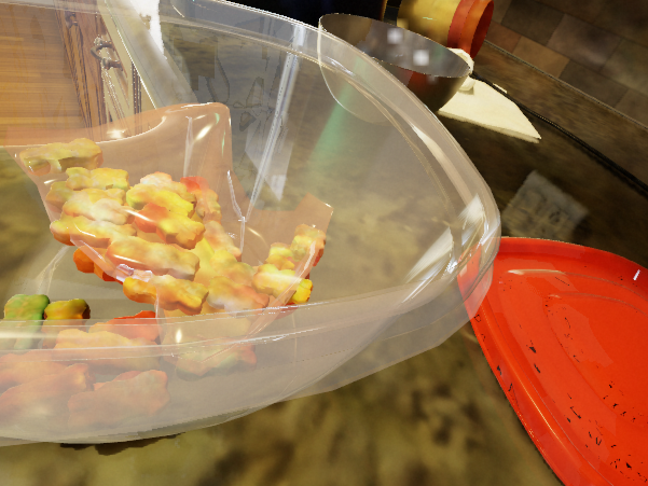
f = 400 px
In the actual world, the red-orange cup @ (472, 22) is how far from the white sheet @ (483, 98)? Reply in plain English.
About 153 millimeters apart.
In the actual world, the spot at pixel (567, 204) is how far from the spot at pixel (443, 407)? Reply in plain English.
About 239 millimeters apart.
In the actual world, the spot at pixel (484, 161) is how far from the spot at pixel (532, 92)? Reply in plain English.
About 300 millimeters apart.
